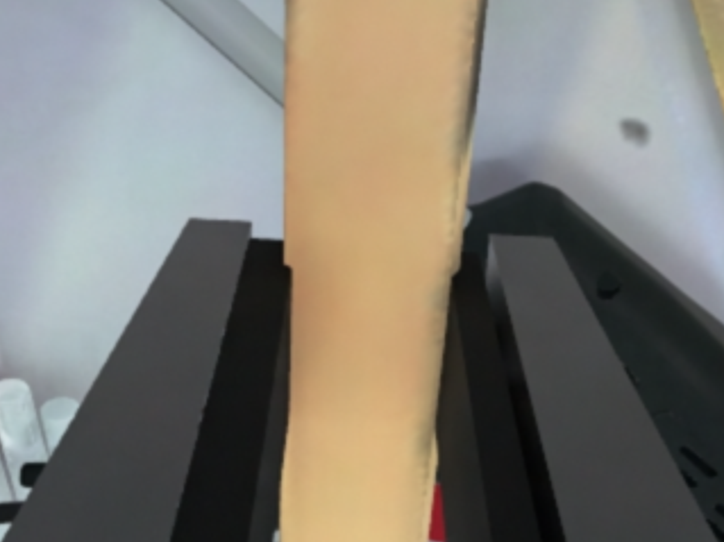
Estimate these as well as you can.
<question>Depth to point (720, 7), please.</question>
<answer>6.9 in.</answer>
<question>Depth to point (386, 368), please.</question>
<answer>3.2 in.</answer>
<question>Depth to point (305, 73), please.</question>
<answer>2.7 in.</answer>
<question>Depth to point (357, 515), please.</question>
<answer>3.5 in.</answer>
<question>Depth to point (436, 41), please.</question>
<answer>2.6 in.</answer>
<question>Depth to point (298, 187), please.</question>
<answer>2.9 in.</answer>
